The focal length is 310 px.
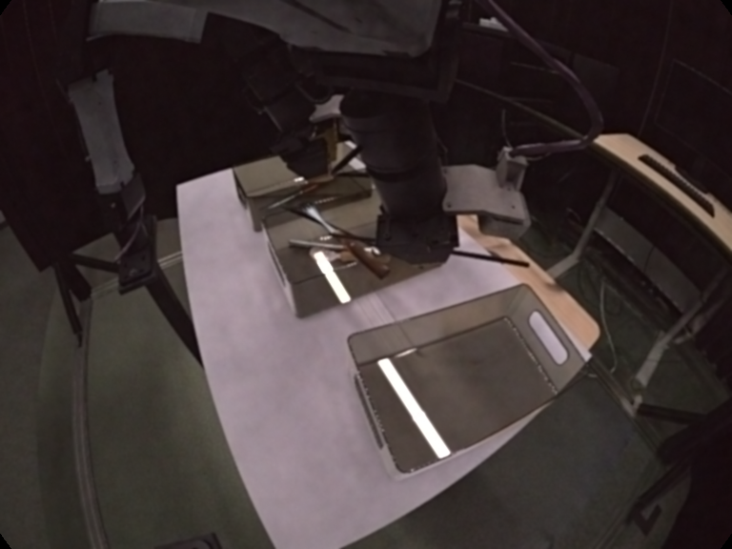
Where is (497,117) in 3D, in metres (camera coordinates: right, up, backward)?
(0.611, 0.731, -1.224)

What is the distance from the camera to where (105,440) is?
2.363 ft

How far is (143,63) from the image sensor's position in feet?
3.129

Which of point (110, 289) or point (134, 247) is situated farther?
point (110, 289)

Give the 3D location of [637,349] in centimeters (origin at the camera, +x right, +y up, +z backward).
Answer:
(131.6, -36.3, -106.1)

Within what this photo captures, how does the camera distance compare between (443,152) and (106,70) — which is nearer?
(443,152)

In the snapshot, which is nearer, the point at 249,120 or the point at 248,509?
the point at 248,509

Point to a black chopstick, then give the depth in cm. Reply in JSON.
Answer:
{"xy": [473, 254], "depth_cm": 33.1}

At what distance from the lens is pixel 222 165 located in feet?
4.822

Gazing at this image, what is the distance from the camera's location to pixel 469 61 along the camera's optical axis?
117.9 cm

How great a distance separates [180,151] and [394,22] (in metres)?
1.718

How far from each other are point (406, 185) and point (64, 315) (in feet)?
6.091

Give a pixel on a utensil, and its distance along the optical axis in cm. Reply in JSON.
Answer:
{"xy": [315, 254], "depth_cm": 48.8}

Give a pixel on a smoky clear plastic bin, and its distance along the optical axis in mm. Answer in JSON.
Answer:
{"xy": [478, 363], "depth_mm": 379}

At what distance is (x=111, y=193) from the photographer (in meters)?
0.367

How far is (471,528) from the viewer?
64.7cm

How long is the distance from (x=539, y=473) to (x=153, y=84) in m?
2.261

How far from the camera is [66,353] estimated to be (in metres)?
0.929

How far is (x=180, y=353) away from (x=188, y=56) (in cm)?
130.7

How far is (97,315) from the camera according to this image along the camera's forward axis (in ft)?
3.601
